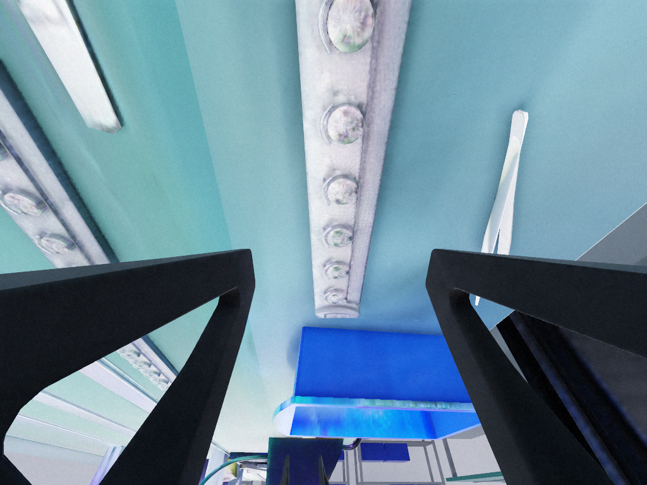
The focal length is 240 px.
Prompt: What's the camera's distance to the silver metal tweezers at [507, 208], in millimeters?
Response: around 141 millimeters

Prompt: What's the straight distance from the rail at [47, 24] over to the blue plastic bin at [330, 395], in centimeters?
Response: around 26.2 centimeters

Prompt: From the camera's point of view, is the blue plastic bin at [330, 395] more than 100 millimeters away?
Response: yes

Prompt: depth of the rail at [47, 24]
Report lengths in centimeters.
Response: around 8.8 centimeters

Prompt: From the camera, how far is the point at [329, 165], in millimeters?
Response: around 118 millimeters

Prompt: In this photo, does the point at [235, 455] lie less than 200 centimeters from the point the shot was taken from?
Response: yes

